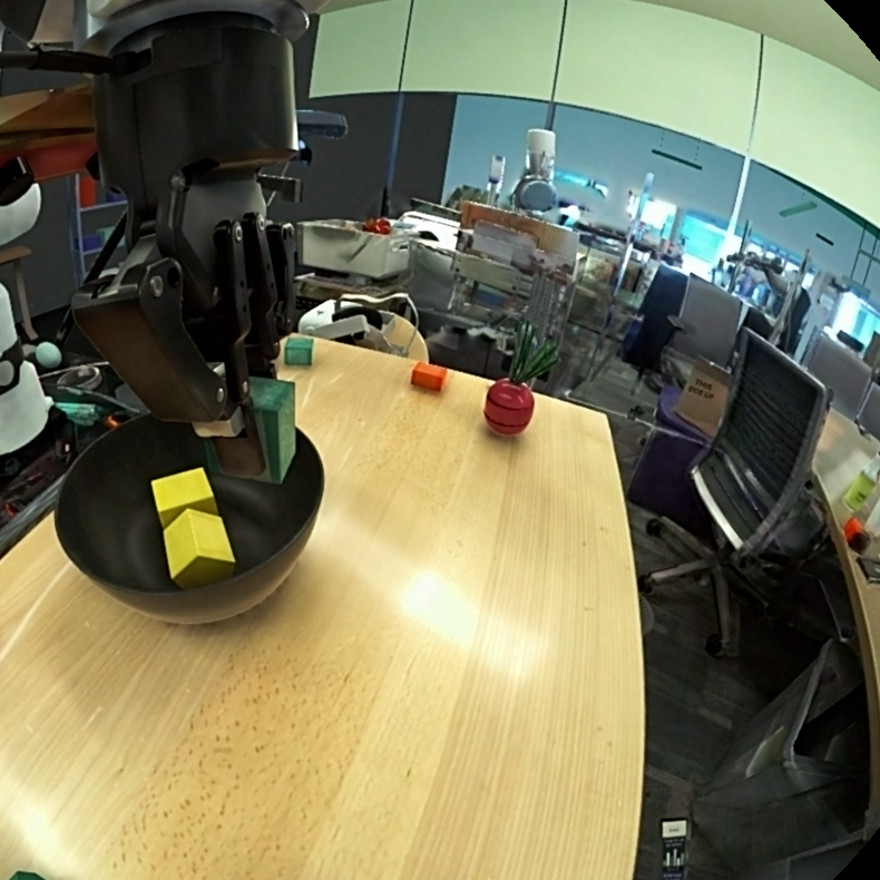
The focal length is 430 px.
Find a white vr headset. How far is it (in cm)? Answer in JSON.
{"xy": [343, 315], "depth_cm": 78.3}
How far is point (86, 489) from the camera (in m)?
0.231
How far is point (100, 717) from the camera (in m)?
0.158
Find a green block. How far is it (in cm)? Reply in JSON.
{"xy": [277, 394], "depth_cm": 17.8}
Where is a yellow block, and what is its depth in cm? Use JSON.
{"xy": [209, 564], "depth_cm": 22.2}
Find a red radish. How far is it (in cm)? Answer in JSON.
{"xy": [501, 398], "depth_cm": 40.1}
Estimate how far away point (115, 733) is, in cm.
15.4
